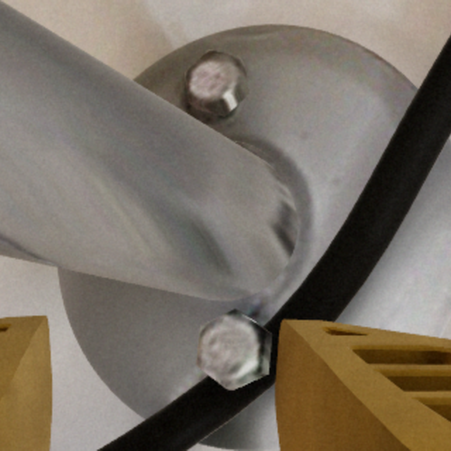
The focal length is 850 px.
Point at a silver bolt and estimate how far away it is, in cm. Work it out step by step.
Location: (234, 357)
Edges: (230, 390), (238, 310)
Size in the image = √((238 - 230)² + (390 - 310)²) = 80 px
Real size ≈ 1.2 cm
Depth = focal length × real size / size in the image = 850 × 1.2 / 80 = 12.8 cm
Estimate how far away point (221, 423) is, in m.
0.14
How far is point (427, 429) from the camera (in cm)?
6.2
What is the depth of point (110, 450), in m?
0.14
